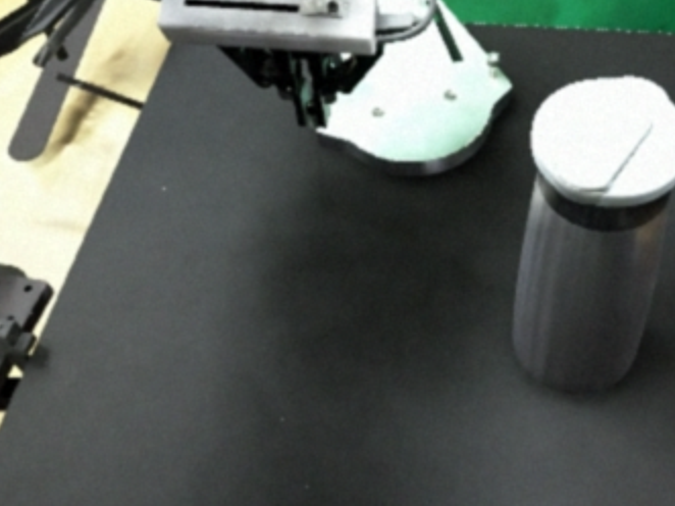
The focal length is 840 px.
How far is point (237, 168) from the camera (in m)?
0.76
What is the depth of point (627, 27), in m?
0.94
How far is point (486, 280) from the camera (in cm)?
68.3
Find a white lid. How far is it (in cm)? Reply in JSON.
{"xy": [600, 129], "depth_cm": 45.5}
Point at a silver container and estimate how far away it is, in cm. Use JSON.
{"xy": [561, 270], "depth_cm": 50.5}
